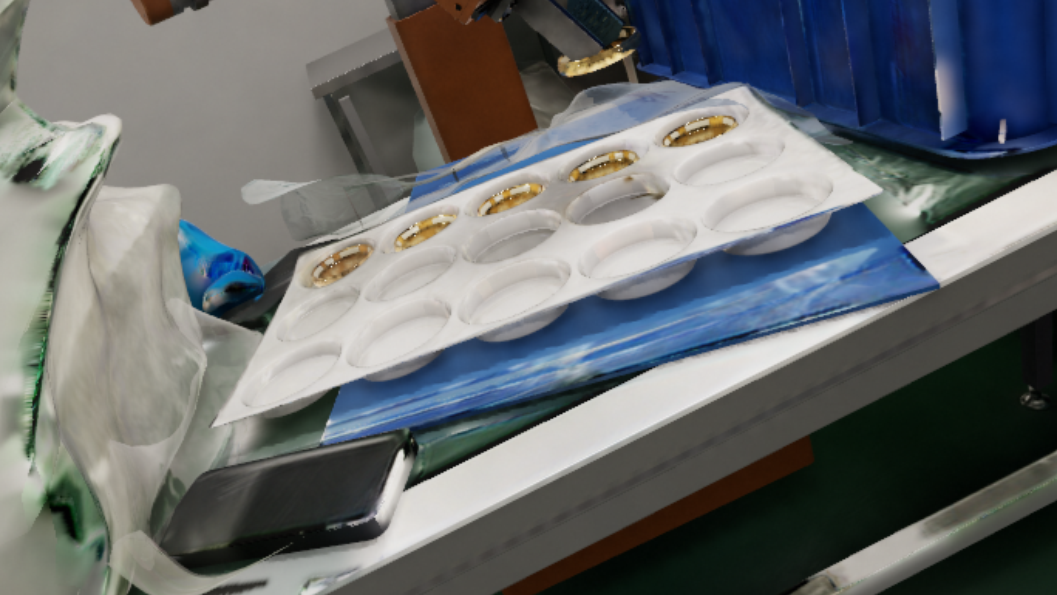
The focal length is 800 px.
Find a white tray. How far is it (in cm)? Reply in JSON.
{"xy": [452, 297], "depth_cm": 59.0}
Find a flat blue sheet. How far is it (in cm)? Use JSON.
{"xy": [581, 336], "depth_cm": 51.2}
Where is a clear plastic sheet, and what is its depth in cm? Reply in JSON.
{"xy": [343, 209], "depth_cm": 87.6}
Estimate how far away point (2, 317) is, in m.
0.391
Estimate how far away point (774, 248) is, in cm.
50.2
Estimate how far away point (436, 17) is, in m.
1.089
